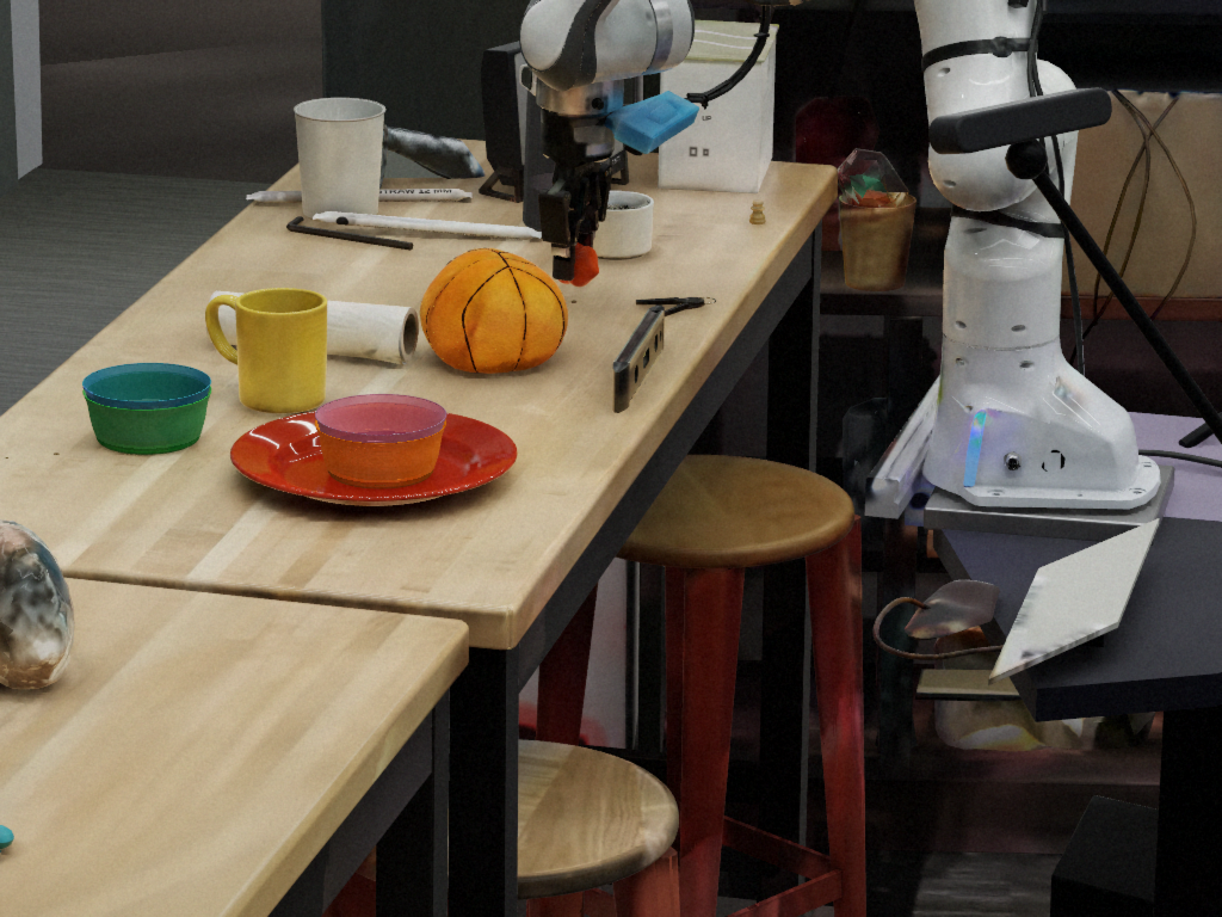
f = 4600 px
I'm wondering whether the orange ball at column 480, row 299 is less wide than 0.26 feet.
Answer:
no
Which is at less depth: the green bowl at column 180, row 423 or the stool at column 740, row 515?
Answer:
the green bowl
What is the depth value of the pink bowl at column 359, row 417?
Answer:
13.8 feet
